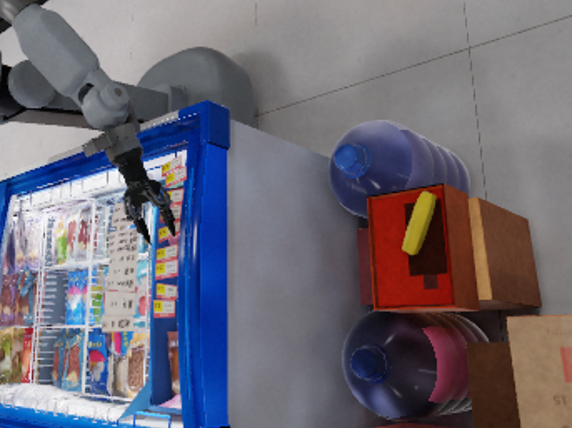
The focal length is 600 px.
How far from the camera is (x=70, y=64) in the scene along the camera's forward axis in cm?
112.6

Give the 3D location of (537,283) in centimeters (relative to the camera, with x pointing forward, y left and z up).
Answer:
(166.1, -62.4, -17.2)

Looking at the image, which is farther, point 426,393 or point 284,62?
point 284,62

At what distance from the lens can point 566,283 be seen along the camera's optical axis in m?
1.633

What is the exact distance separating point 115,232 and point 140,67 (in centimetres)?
159.6

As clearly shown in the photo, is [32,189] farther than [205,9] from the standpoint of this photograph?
No

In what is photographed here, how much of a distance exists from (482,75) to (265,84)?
81.4 centimetres

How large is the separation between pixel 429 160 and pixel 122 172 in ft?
2.585

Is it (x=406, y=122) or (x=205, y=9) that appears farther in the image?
(x=205, y=9)

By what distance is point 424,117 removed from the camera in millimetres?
1920

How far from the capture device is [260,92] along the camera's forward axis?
2337mm

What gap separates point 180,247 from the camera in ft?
4.278

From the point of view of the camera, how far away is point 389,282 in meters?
1.399

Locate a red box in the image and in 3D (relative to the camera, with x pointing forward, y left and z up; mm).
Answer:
(412, 282), at (1367, -264, -144)

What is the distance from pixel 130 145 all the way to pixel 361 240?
2.584 feet

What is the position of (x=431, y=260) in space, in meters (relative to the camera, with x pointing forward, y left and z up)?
(1.350, -0.299, -0.096)

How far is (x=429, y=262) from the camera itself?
1352mm

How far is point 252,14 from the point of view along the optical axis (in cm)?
243.0
